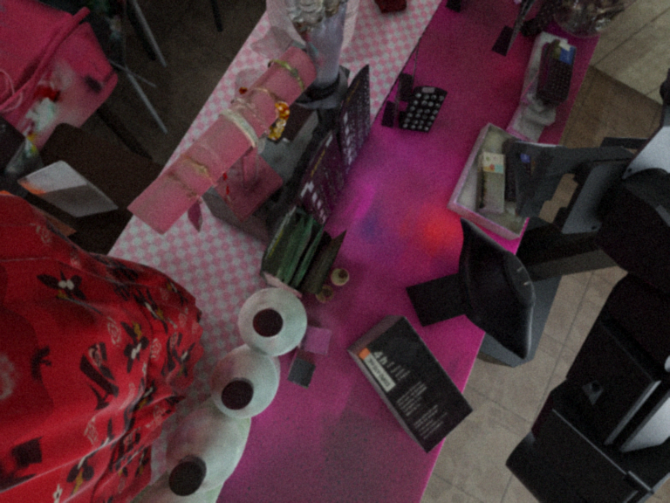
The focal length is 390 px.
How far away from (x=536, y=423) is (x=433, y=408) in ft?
0.574

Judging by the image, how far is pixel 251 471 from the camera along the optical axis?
0.626 meters

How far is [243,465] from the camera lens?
0.627 meters

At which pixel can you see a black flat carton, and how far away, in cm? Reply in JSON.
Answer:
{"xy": [388, 367], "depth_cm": 58.6}

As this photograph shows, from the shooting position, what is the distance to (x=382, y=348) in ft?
1.934

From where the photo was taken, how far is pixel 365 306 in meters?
0.695

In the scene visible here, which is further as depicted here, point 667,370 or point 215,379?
point 215,379

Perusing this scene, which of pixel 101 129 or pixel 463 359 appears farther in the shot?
pixel 101 129

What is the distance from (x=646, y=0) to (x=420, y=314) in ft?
6.518

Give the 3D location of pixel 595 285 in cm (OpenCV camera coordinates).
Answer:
(123.6, 16.4, 186.7)

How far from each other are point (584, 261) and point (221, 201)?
90.1 cm

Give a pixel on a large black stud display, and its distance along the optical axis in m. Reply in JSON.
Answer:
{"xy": [352, 113], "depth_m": 0.617}

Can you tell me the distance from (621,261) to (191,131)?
2.211ft

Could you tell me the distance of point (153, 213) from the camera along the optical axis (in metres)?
0.373

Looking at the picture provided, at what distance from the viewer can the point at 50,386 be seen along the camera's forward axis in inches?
7.50

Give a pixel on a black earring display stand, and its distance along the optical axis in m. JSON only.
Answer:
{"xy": [504, 42], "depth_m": 0.667}

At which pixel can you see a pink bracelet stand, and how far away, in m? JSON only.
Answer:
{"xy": [269, 99], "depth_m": 0.407}

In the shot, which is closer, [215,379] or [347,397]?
[215,379]

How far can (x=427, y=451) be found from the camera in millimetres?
571

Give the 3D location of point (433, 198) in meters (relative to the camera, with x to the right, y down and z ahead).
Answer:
(0.187, -0.100, 0.748)

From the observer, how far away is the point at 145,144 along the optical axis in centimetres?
172.8
